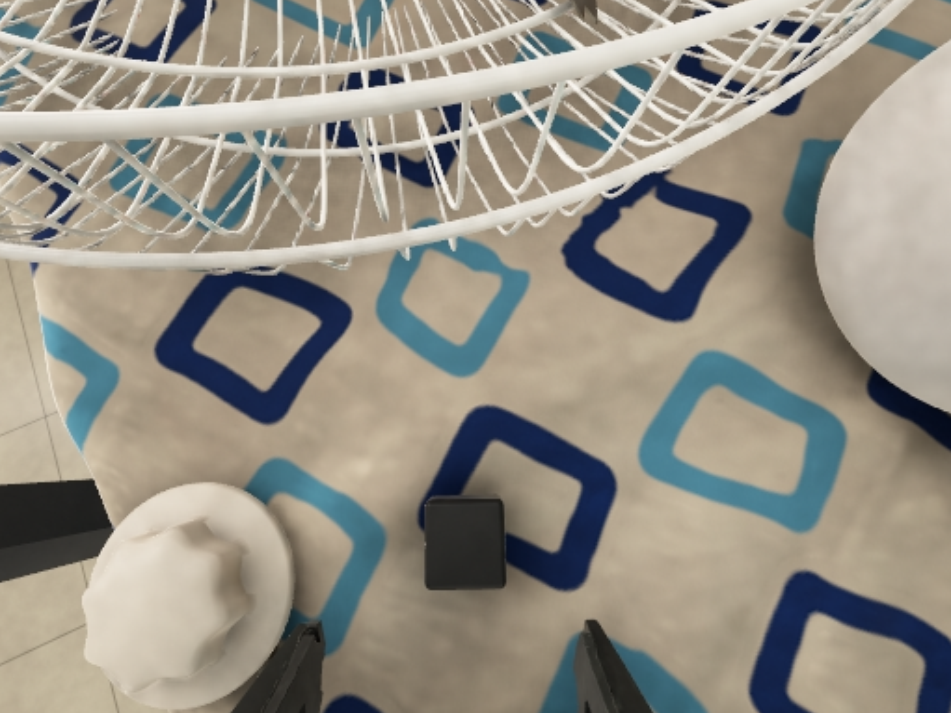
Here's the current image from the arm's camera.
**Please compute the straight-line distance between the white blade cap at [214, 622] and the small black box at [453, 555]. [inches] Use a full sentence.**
Going straight from the white blade cap at [214, 622] to the small black box at [453, 555] covers 2.4 inches.

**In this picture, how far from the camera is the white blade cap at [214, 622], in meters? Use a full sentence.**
Looking through the camera, the white blade cap at [214, 622] is about 0.111 meters away.

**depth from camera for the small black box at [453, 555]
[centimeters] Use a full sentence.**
Seen from the camera, the small black box at [453, 555] lies at a depth of 11.4 centimeters.

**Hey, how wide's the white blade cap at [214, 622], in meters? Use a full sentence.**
Edge to edge, the white blade cap at [214, 622] spans 0.057 meters.

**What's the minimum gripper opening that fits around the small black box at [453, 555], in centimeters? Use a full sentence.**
Side to side, the width of the small black box at [453, 555] is about 2.1 centimeters.

